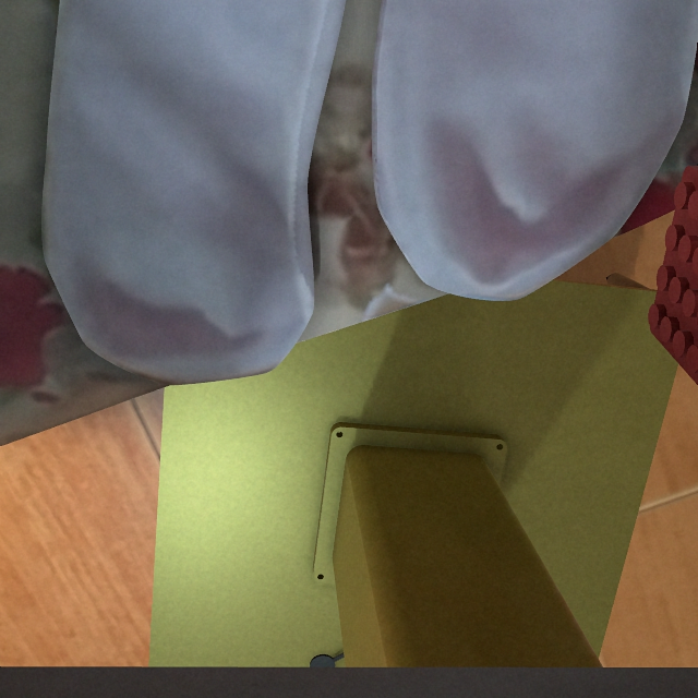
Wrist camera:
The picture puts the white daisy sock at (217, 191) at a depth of 22.2 cm.
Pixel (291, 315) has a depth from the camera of 23.4 cm.
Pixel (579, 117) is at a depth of 22.2 cm.
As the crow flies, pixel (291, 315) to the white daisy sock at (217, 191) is 4.3 cm.
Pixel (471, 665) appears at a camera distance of 46.1 cm.
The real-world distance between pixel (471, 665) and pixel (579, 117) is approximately 35.3 cm.
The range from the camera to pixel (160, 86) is 21.3 cm.
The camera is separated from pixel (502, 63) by 21.4 cm.
